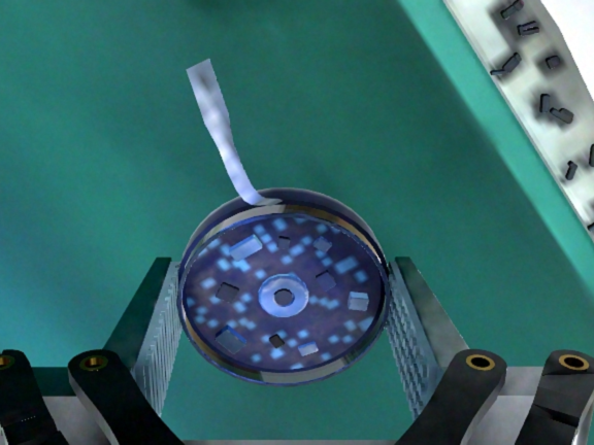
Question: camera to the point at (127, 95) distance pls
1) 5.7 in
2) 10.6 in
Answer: 2)

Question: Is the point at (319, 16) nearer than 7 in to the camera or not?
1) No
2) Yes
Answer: 1)

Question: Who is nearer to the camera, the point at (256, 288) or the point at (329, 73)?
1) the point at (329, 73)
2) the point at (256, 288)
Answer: 2)

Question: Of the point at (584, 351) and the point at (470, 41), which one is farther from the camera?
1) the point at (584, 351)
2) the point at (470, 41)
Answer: 1)

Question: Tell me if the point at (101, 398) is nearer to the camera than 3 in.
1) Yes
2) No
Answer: 2)

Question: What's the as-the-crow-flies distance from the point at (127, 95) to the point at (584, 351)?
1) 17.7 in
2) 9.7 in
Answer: 2)

